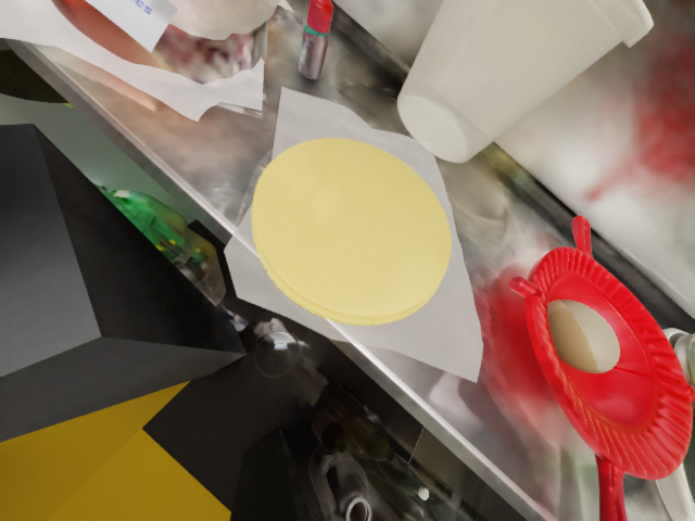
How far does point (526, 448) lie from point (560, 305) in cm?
11.0

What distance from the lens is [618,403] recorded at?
179mm

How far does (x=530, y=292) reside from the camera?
0.163 metres

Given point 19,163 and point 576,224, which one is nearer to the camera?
point 19,163

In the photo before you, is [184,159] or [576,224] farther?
[576,224]

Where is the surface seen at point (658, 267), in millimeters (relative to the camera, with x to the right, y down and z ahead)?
(360, 8, 256)

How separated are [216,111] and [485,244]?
0.270 metres

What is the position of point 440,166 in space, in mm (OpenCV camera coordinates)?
(105, -106, 250)

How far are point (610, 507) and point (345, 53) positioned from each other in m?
0.455

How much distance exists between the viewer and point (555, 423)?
170 millimetres

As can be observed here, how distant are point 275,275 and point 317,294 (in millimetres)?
28

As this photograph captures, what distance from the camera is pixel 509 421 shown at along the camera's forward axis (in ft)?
0.519

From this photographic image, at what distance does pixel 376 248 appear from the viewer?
0.160 m

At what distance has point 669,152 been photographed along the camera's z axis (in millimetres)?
194

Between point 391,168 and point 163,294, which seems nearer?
point 391,168

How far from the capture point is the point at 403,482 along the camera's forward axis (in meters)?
0.797

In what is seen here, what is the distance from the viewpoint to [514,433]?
6.13 inches

